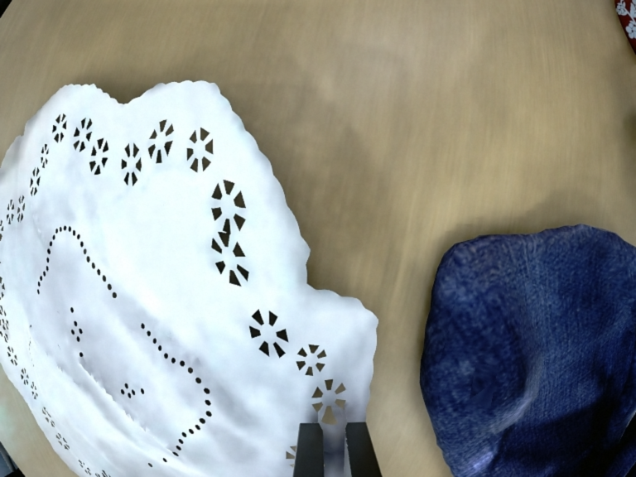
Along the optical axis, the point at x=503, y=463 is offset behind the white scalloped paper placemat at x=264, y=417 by 20 mm.
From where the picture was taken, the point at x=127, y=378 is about 87 mm away.
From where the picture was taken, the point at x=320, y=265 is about 101 mm away.
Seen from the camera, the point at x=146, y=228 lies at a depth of 82 mm.
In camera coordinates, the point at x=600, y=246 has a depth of 81 mm.
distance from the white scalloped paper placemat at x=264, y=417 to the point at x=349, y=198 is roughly 78 mm
